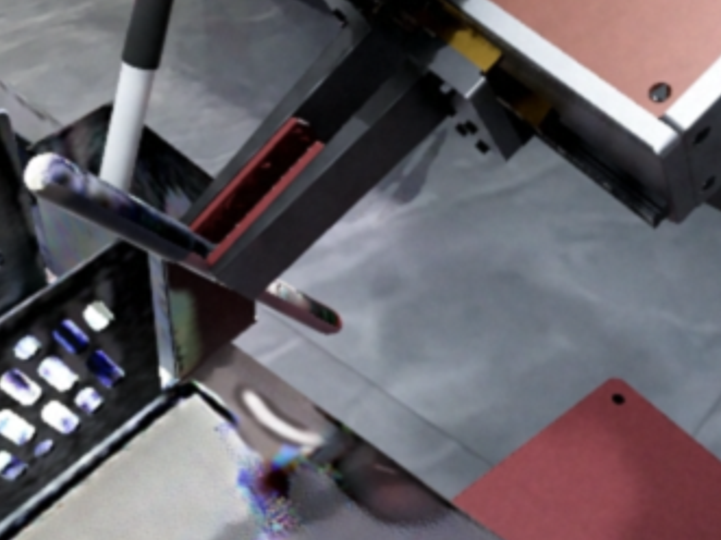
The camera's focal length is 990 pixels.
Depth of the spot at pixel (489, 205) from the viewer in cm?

156.7cm

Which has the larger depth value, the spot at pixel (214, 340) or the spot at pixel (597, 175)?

The spot at pixel (214, 340)

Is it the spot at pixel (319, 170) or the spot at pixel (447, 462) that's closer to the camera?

The spot at pixel (319, 170)

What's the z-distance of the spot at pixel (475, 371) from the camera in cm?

135.6cm

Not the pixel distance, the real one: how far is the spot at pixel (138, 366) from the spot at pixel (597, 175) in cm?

19.5cm

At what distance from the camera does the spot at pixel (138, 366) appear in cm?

36.4cm

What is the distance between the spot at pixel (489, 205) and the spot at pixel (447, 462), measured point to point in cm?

47.1cm

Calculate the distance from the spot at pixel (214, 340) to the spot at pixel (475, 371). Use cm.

98.5cm

